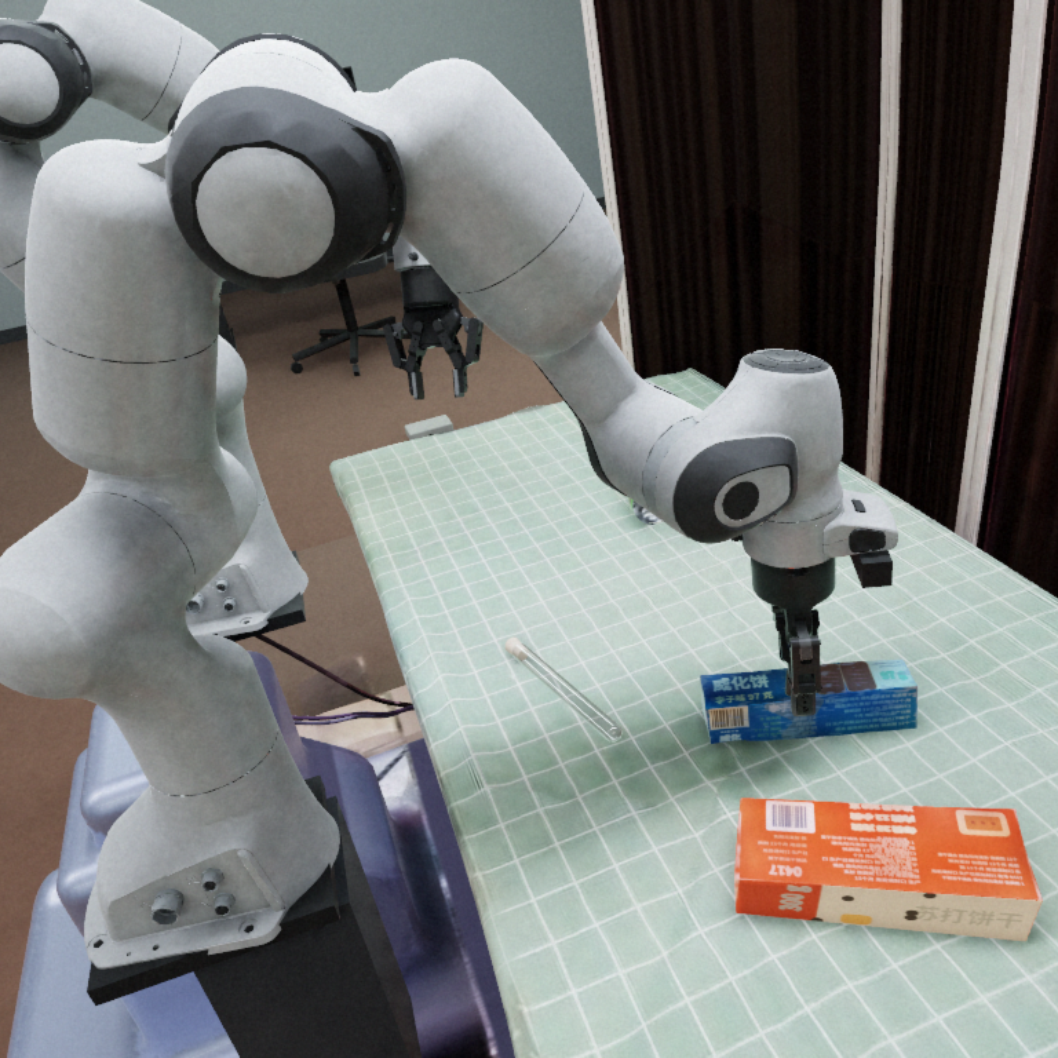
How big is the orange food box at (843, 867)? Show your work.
Physical size ≈ 22.2 cm
Endpoints: (735, 863), (1034, 875)
Apparent size = √((1034 − 735)² + (875 − 863)²) = 299 px
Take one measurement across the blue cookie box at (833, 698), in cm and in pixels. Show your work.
Physical size ≈ 20.4 cm
Endpoints: (702, 709), (917, 692)
Apparent size = √((917 − 702)² + (709 − 692)²) = 216 px
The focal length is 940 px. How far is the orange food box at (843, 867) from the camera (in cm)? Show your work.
Depth = focal length × physical size / apparent size = 940 × 22.2 / 299 = 69.8 cm
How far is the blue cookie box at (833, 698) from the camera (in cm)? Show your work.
Depth = focal length × physical size / apparent size = 940 × 20.4 / 216 = 88.8 cm
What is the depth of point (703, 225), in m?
1.723
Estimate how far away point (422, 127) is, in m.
0.526
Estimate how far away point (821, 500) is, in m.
0.784
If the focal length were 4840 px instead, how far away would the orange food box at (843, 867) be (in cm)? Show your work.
Depth = focal length × physical size / apparent size = 4840 × 22.2 / 299 = 359.4 cm
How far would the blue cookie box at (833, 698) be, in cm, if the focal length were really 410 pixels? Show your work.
Depth = focal length × physical size / apparent size = 410 × 20.4 / 216 = 38.7 cm
